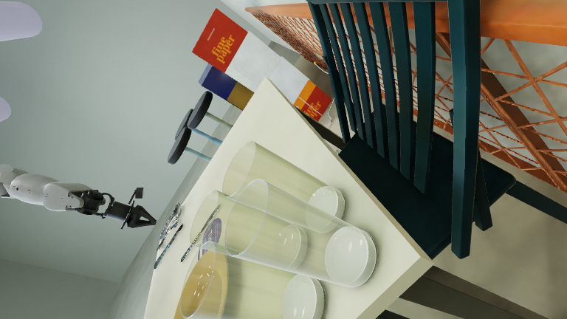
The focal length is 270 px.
| line length the surface at (428, 263) to the clear glass @ (349, 256) | 76mm |
| deeper object, the surface at (331, 36) vs the clear glass @ (349, 256) | the surface at (331, 36) |
| lens-to-red paper box @ (218, 32) distance | 1556mm |
| the bar stool @ (193, 122) z-depth | 2054mm |
